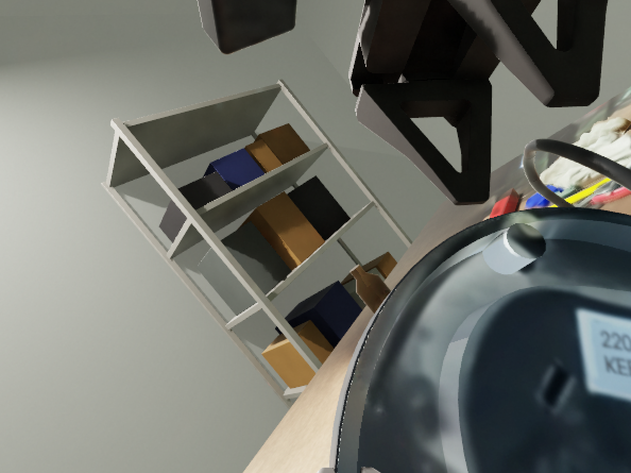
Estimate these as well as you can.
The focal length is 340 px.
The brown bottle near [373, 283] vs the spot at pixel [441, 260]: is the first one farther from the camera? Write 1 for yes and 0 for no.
1

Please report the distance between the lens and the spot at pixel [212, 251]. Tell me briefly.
Around 1.319 m.

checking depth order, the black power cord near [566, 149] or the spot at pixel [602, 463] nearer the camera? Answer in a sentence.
Pretty sure it's the spot at pixel [602, 463].

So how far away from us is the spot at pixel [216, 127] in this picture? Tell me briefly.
1.754 m or so.

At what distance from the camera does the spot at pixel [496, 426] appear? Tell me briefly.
Roughly 0.076 m from the viewpoint.

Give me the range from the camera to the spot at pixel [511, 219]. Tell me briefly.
Looks like 0.105 m.

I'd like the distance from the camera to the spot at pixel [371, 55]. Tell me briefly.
About 0.164 m from the camera.

